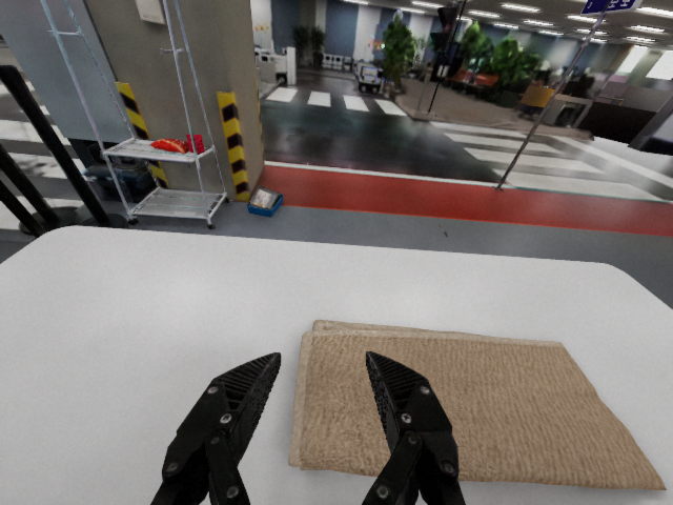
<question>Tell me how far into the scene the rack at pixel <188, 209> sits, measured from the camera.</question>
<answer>69.3 inches</answer>
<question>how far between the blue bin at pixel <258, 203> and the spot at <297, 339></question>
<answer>69.5 inches</answer>
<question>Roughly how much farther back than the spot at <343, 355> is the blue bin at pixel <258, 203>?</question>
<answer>64.3 inches</answer>
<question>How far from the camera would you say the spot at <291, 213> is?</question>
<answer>79.6 inches</answer>
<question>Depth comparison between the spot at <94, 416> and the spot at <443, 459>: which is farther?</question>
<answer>the spot at <94, 416></answer>
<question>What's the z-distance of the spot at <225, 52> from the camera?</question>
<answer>57.4 inches</answer>
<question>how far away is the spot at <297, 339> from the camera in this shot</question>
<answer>13.2 inches</answer>
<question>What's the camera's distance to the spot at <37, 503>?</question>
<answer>7.9 inches</answer>
